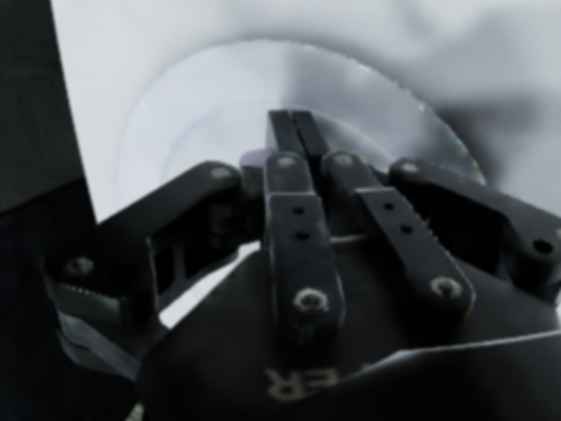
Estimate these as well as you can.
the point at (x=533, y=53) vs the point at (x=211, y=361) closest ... the point at (x=211, y=361)
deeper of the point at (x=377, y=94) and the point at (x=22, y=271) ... the point at (x=22, y=271)
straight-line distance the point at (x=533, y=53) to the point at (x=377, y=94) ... 54 millimetres
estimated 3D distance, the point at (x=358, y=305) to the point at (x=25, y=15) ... 1564 millimetres
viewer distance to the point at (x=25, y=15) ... 1271 millimetres
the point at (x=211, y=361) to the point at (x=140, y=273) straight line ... 24 millimetres
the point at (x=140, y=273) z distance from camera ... 89 millimetres
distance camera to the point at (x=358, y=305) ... 90 millimetres
